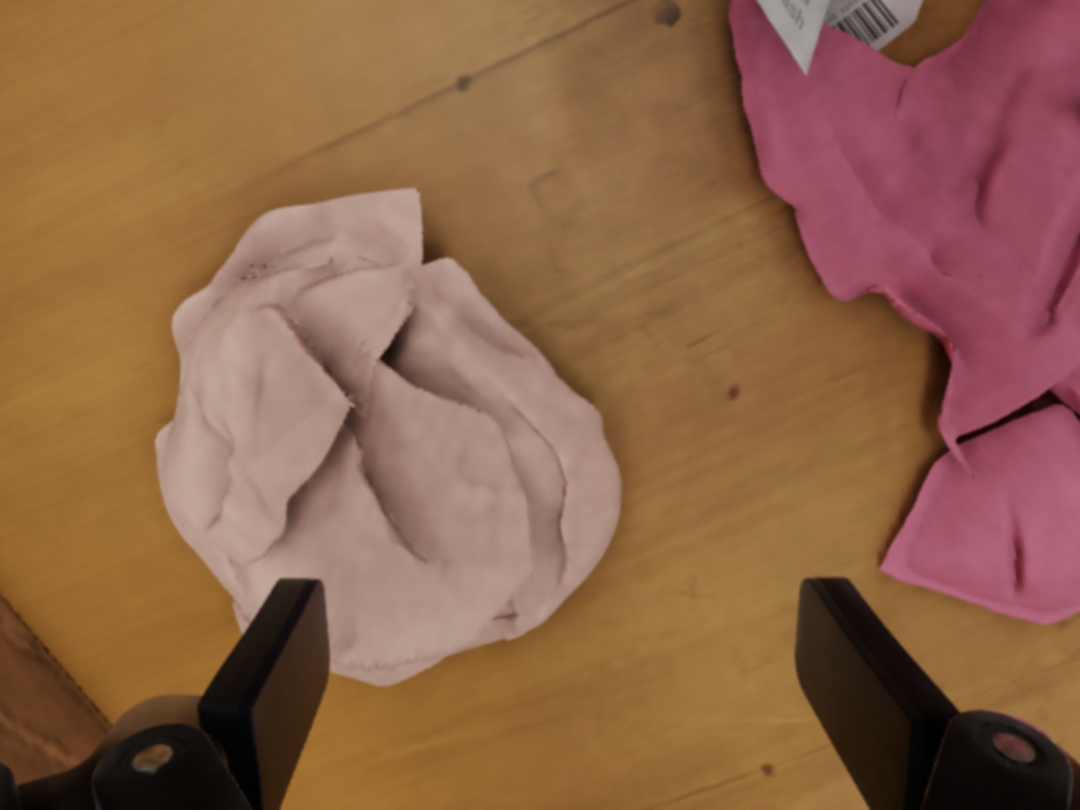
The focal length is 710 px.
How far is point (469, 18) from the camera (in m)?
0.234
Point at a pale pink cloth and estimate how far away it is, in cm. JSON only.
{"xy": [413, 376], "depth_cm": 21.9}
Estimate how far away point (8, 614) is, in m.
0.287
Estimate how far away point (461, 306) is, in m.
0.208
